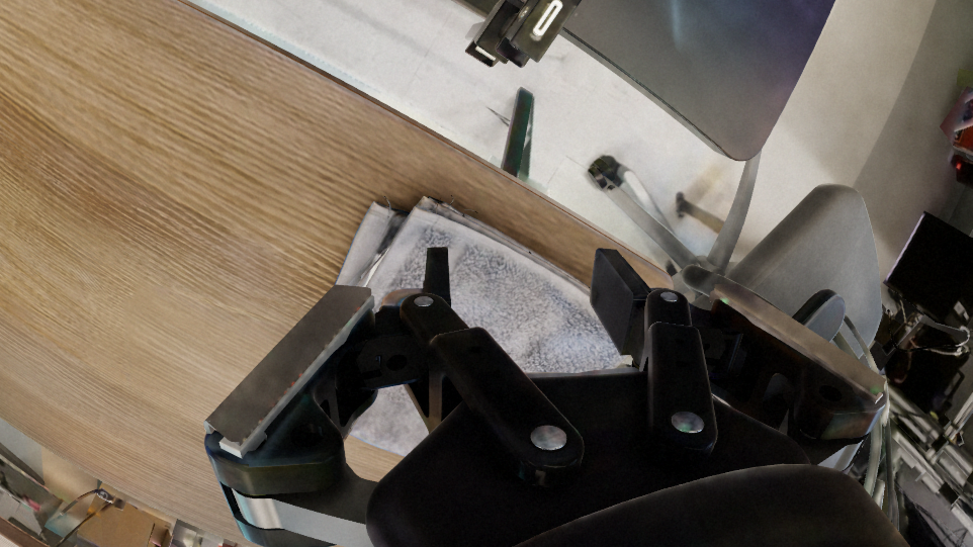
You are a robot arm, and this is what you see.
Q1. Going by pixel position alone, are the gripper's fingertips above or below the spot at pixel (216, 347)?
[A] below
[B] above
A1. B

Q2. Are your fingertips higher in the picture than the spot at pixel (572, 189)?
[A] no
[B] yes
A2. A

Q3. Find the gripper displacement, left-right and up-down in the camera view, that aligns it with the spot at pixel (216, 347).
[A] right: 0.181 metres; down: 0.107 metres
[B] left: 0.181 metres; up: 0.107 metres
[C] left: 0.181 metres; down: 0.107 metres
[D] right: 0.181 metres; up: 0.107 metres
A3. C

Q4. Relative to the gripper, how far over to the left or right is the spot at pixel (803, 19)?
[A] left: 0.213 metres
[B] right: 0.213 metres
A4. B

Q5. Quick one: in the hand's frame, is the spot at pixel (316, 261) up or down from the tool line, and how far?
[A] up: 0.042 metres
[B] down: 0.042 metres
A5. B

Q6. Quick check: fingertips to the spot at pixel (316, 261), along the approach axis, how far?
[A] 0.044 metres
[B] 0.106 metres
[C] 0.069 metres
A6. B

